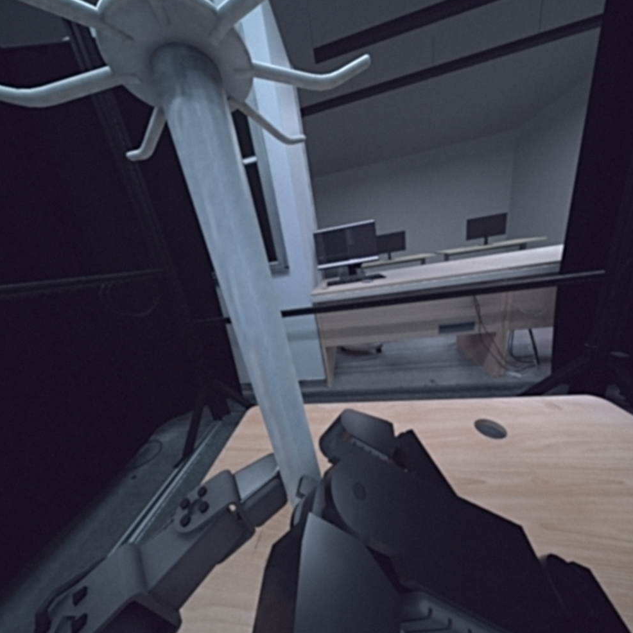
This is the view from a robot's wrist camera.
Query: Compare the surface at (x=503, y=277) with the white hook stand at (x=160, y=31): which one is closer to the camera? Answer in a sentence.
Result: The white hook stand at (x=160, y=31) sits closer.
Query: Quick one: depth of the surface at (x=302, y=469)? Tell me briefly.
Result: Maybe 3.6 inches.
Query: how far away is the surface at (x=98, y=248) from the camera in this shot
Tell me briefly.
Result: Looks like 45.7 inches.
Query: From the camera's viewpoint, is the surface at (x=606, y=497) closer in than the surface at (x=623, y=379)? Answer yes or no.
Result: yes
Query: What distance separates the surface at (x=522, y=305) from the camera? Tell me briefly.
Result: Around 49.3 inches.
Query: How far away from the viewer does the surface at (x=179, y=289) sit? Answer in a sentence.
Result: Its depth is about 46.1 inches.
